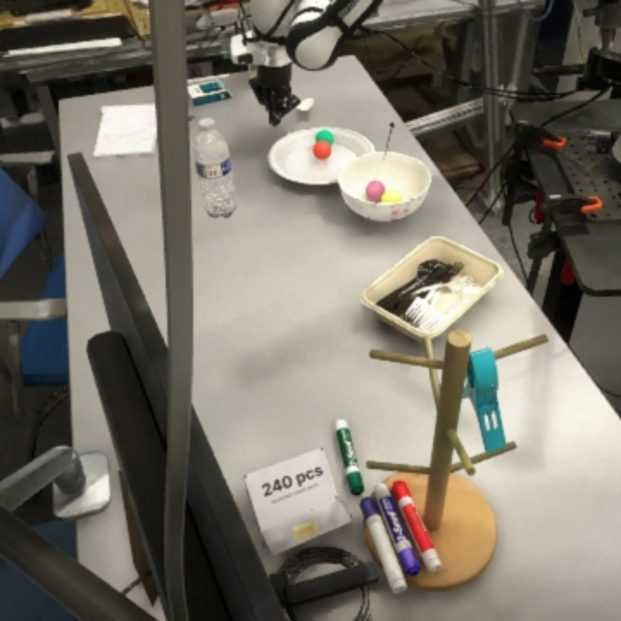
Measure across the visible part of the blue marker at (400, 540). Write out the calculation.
Physical size: about 12.5 cm
Edge pixels: (378, 483), (415, 576)
Size in pixels = sqrt((415 - 378)^2 + (576 - 483)^2) = 100 px
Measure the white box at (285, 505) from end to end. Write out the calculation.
Physical size: about 10.7 cm
Edge pixels: (253, 517), (334, 488)
Size in pixels = sqrt((334 - 253)^2 + (517 - 488)^2) = 86 px
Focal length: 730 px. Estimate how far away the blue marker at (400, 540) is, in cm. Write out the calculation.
Distance from the camera = focal length * physical size / size in pixels = 730 * 12.5 / 100 = 91.2 cm
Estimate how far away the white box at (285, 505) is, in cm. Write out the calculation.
Distance from the camera = focal length * physical size / size in pixels = 730 * 10.7 / 86 = 90.8 cm
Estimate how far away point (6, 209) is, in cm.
167.9
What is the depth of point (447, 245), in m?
1.272
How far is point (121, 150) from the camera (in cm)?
160.0
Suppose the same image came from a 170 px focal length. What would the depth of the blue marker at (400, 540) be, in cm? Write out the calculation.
Distance from the camera = focal length * physical size / size in pixels = 170 * 12.5 / 100 = 21.2 cm
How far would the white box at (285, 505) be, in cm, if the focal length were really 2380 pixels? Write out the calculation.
Distance from the camera = focal length * physical size / size in pixels = 2380 * 10.7 / 86 = 296.1 cm
